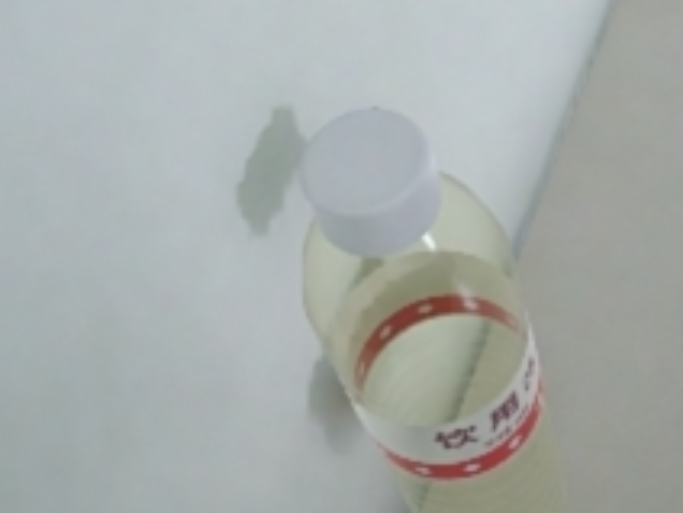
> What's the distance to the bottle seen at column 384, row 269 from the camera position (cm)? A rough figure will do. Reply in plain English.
Relative to the camera, the bottle seen at column 384, row 269 sits at a depth of 30 cm.
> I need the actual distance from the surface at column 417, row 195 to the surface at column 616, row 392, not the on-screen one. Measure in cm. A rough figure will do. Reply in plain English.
distance from the surface at column 417, row 195 to the surface at column 616, row 392 is roughly 23 cm
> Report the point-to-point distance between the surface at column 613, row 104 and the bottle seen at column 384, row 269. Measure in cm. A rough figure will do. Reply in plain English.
The distance from the surface at column 613, row 104 to the bottle seen at column 384, row 269 is 29 cm.
